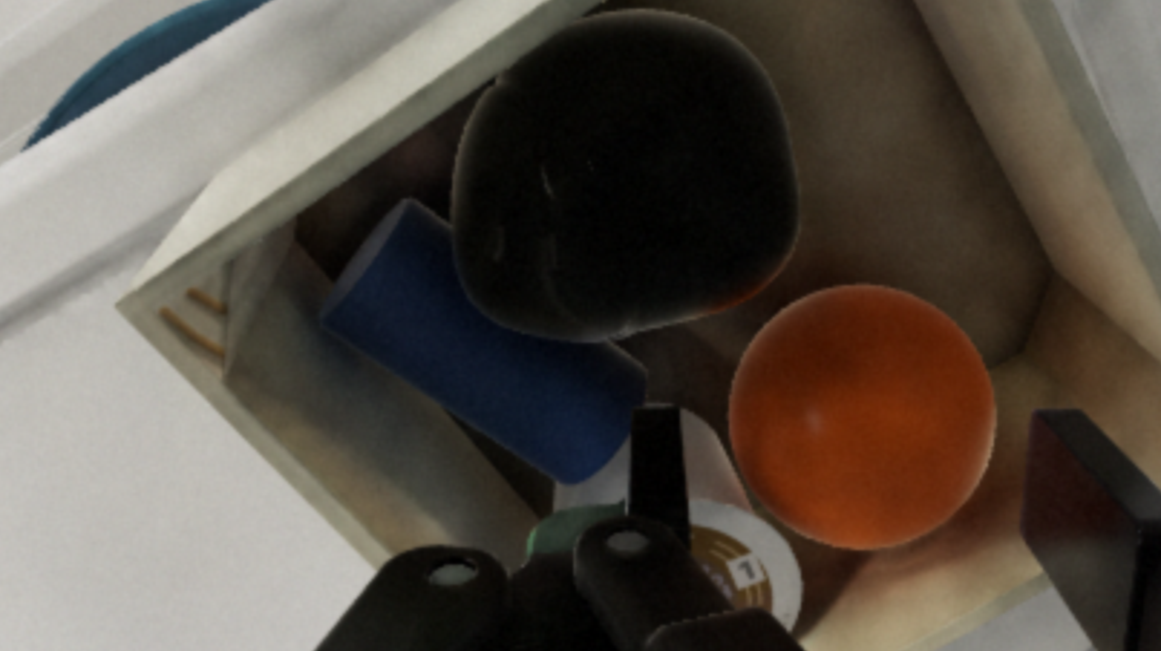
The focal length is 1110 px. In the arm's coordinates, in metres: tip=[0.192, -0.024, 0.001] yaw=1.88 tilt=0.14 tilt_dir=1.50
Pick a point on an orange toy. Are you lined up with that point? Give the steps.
Orange toy: pixel (813, 398)
Going straight down, the gripper lands at: (806, 403)
Offset right in the image ~ 0.000 m
Offset up in the image ~ 0.001 m
Image right, in the arm's axes = (cos(yaw), sin(yaw)) = (cos(1.88), sin(1.88)) = (-0.304, 0.953)
Image up, in the arm's axes = (-sin(yaw), cos(yaw)) = (-0.953, -0.304)
Move = offset right * image right + offset up * image up = 0.000 * (-0.304, 0.953) + 0.001 * (-0.953, -0.304) = (-0.001, 0.000) m
Goal = tip + move = (0.192, -0.024) + (-0.001, 0.000) = (0.191, -0.024) m
Distance to move = sqrt((-0.001)**2 + 0.000**2) = 0.001 m
Lined up (within 0.02 m)? 0.001 < 0.02, so yes
